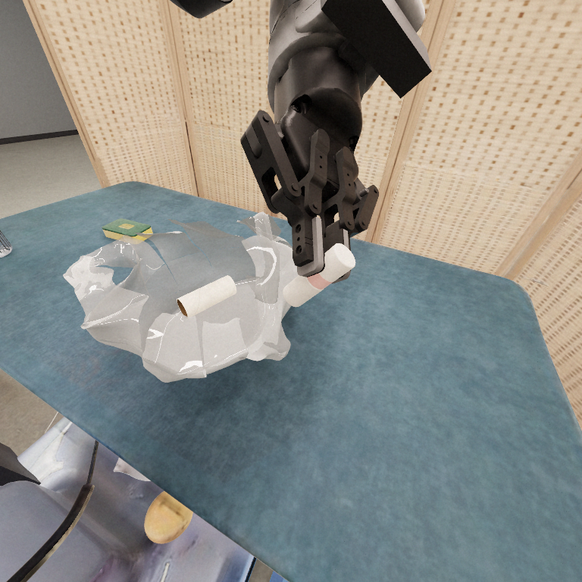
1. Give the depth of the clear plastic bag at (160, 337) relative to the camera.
31.5cm
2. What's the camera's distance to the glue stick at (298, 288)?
18.5cm
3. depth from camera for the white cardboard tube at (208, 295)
47.7cm
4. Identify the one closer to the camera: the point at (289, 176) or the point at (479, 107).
The point at (289, 176)
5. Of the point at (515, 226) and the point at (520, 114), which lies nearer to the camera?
The point at (520, 114)
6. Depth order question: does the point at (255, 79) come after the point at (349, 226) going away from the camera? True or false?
True
